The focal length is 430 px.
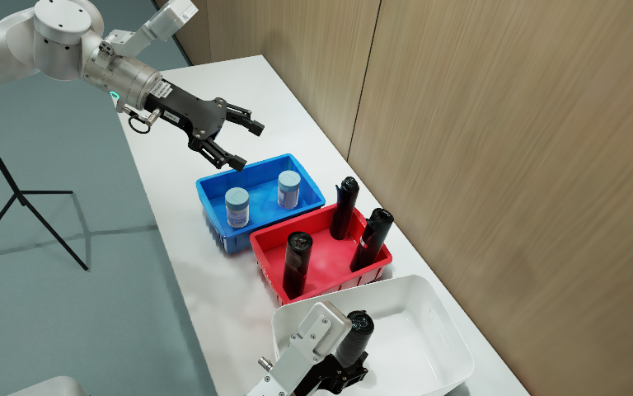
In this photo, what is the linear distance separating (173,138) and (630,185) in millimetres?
993

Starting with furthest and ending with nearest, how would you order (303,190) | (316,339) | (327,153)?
(327,153)
(303,190)
(316,339)

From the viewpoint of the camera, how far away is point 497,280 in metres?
0.777

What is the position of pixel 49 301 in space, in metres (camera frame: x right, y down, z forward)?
(-0.920, 0.356, 1.476)

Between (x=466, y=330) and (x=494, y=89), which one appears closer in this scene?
(x=494, y=89)

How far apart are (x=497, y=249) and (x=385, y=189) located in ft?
1.085

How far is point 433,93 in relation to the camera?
0.788m

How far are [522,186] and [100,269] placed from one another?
1.466 meters

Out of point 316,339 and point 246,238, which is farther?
point 246,238

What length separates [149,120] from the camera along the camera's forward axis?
1.736ft

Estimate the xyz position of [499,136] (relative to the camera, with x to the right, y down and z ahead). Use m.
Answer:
(0.290, -0.098, 0.682)

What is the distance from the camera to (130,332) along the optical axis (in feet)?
4.710

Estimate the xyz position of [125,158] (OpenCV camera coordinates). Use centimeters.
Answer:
(-87.8, -18.0, 197.4)

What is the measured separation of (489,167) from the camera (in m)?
0.717

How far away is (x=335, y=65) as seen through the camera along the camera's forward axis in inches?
42.15

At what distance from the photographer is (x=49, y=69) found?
533mm

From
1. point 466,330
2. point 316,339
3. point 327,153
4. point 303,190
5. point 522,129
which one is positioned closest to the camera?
point 316,339

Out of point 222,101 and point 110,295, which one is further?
point 110,295

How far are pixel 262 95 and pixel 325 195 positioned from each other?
443mm

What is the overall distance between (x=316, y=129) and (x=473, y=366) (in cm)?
76.1

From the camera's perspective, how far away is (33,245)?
63.67 inches

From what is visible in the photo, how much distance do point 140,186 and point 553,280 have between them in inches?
65.60

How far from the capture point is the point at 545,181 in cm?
63.0
